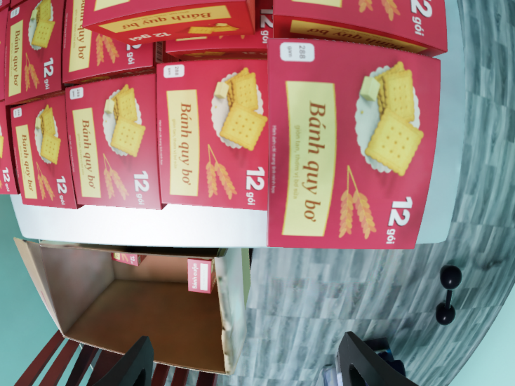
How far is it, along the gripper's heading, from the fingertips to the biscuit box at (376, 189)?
Roughly 4.7 cm.
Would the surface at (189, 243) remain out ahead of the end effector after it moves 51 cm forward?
No.
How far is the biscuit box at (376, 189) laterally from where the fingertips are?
Right by 6.8 cm.
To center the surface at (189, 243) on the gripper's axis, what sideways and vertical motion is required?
Left by 6.8 cm, down by 10.0 cm.
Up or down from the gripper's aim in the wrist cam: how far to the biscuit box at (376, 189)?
Up by 5.8 cm.
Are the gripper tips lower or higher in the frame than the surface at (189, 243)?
Lower.
